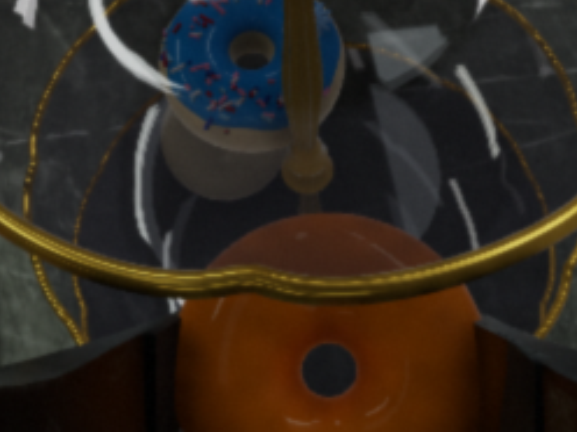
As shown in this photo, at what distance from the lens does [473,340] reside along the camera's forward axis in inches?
4.81

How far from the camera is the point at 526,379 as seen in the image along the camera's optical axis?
0.088 meters

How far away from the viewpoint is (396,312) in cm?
12.3

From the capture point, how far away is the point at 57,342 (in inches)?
12.57

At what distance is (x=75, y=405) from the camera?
8.5cm

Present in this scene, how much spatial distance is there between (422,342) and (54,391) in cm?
7.2

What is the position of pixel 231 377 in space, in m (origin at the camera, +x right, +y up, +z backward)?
(-0.012, -0.033, -0.123)

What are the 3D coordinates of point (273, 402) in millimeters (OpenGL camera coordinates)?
(-4, -38, -122)

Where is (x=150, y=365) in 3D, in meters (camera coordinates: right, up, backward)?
(-0.026, -0.029, -0.113)

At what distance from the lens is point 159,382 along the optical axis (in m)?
0.116

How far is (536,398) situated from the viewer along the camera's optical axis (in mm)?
83

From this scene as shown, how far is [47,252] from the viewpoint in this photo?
73 mm

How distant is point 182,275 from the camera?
71mm
